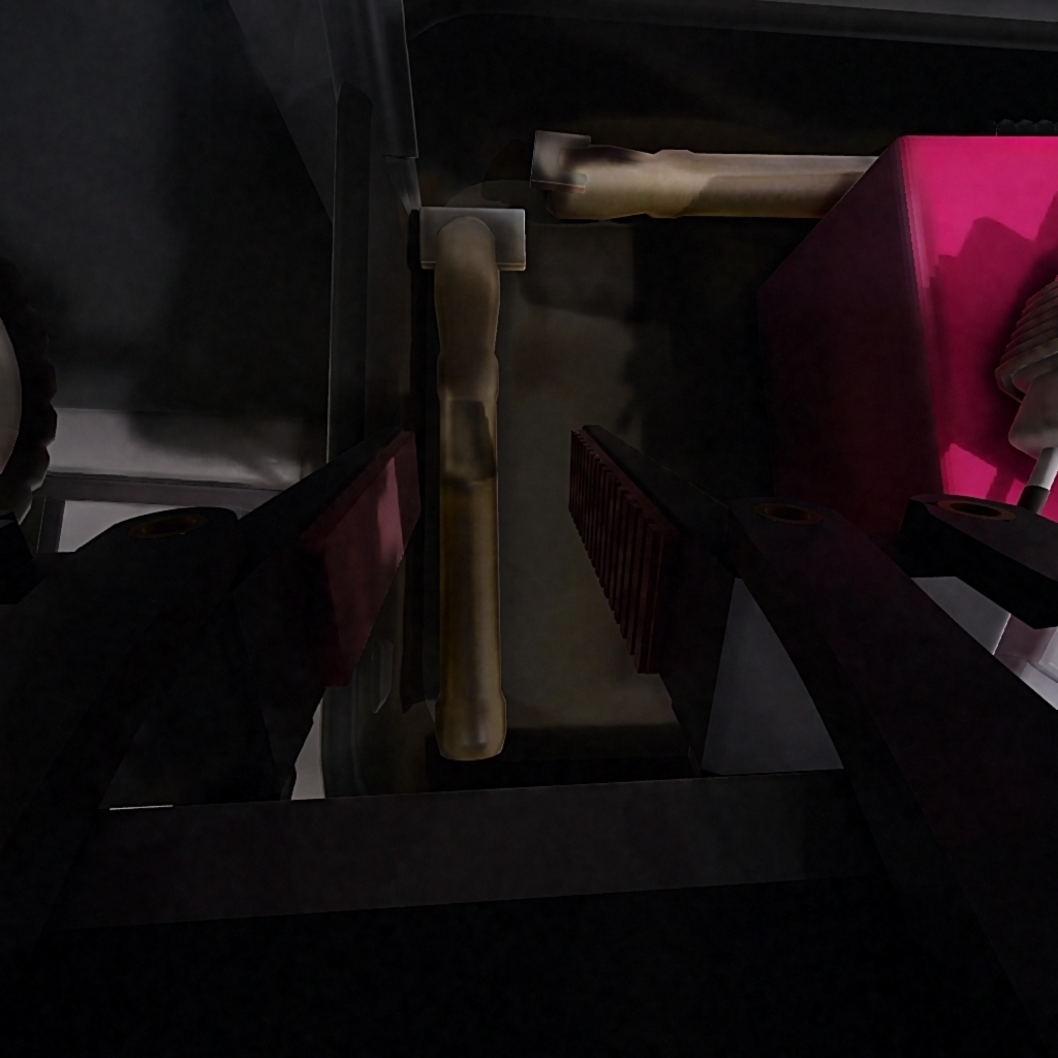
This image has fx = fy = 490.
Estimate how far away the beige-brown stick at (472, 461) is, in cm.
16.0
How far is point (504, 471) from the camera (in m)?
0.191
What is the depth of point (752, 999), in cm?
1.6
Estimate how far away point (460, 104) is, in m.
0.171
